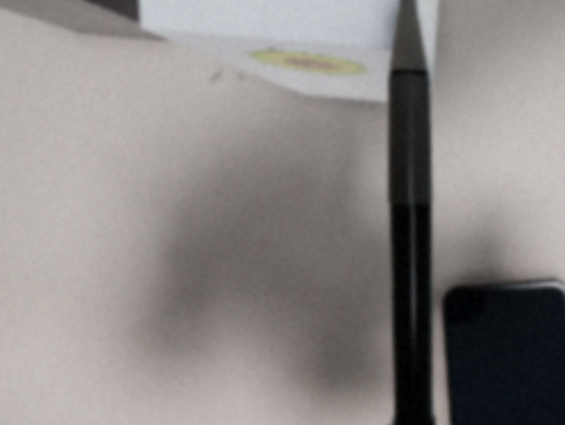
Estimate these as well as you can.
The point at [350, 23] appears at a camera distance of 5.8 inches.
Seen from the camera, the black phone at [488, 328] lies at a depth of 11.6 inches.
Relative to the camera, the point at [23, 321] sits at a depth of 15.0 inches.
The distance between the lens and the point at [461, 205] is 11.8 inches.
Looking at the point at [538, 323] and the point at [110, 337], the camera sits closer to the point at [538, 323].
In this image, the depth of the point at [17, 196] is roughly 14.7 inches.
